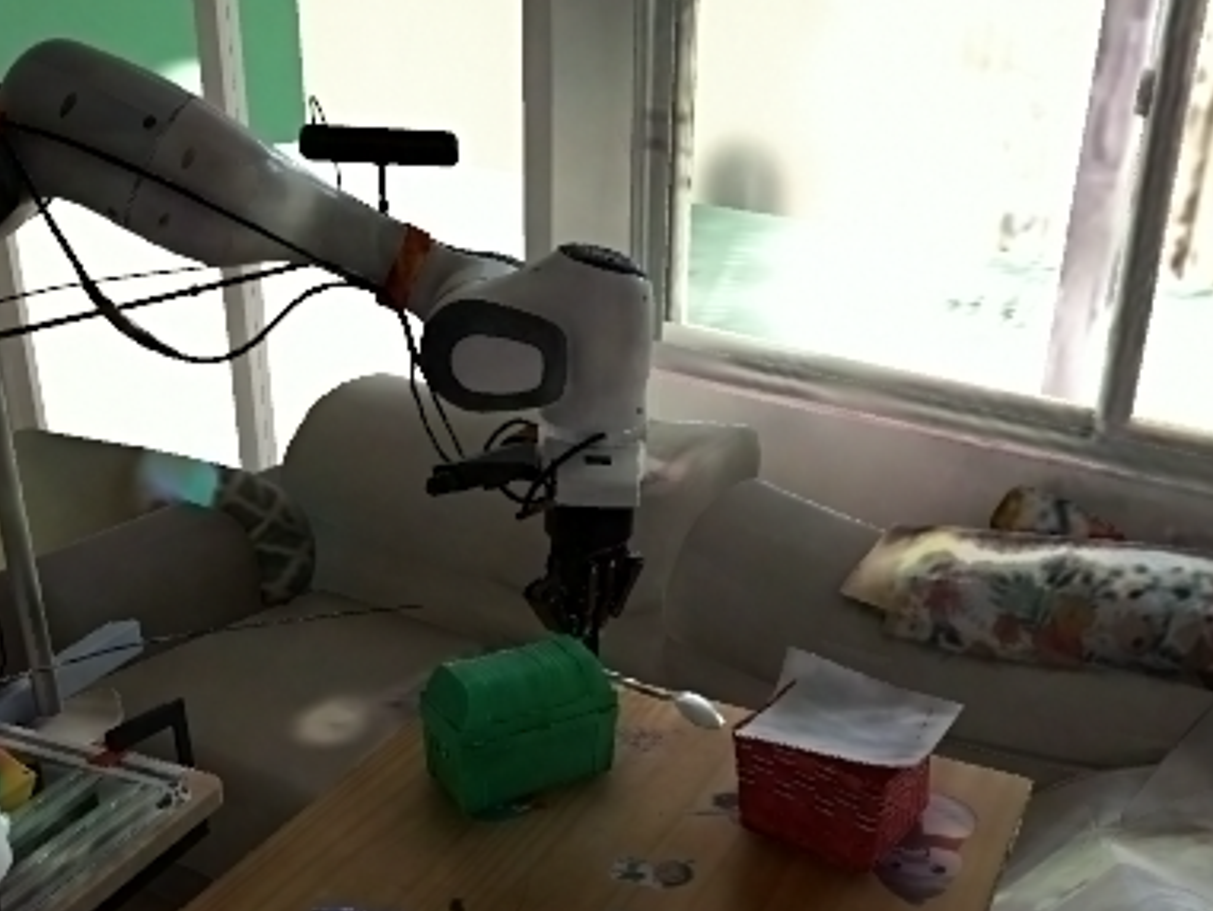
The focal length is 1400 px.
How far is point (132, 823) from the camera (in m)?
1.432
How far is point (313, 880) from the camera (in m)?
0.979
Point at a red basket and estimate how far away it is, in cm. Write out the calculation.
Location: (775, 788)
Opposite edges: (732, 732), (907, 832)
Size in the image = sqrt((907 - 732)^2 + (832 - 732)^2) = 202 px
True size ≈ 15.6 cm
Distance = focal length * true size / size in the image = 1400 * 15.6 / 202 = 108.1 cm
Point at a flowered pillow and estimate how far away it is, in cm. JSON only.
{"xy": [1007, 587], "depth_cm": 212.1}
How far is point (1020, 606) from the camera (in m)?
2.102
